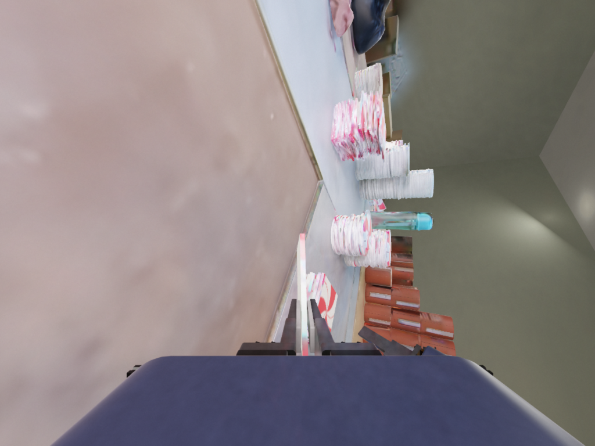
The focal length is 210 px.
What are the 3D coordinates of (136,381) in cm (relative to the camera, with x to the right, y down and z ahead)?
(-5.7, 5.6, 7.3)

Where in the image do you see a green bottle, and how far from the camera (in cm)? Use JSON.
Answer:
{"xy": [401, 220], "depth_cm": 79.5}

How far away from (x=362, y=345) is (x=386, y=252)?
47.4 cm

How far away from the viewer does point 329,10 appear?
489 millimetres

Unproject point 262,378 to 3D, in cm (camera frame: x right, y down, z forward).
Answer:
(-1.2, 5.6, 7.4)

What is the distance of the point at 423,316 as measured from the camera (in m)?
0.769

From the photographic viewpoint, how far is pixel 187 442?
0.052 metres

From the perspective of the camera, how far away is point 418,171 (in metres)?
0.724

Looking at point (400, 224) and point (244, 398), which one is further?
point (400, 224)

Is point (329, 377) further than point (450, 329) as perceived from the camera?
No

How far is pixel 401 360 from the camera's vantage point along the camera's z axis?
8.4 centimetres

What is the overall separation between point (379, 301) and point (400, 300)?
0.076 meters

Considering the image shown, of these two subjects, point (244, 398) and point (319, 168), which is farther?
point (319, 168)

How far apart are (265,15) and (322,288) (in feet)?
1.307

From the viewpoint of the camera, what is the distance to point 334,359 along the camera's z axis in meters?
0.085

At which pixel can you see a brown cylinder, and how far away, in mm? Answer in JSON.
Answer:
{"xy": [399, 300], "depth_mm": 809}

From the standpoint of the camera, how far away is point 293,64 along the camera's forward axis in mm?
336

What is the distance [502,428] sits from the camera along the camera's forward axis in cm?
5.6
